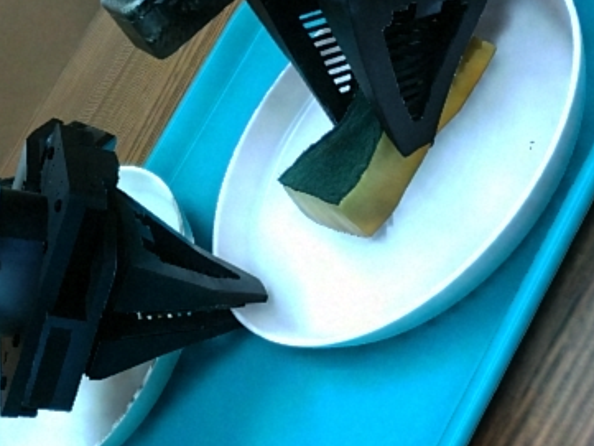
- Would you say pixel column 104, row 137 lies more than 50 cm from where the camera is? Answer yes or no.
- no
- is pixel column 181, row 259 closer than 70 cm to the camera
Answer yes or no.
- yes
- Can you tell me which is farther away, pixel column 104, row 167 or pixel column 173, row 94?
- Probably pixel column 173, row 94.
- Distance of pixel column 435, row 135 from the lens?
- Pixel column 435, row 135 sits about 32.8 cm away.
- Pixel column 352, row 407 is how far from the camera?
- Roughly 29.9 cm.
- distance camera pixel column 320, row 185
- I'd estimate 32.4 cm.
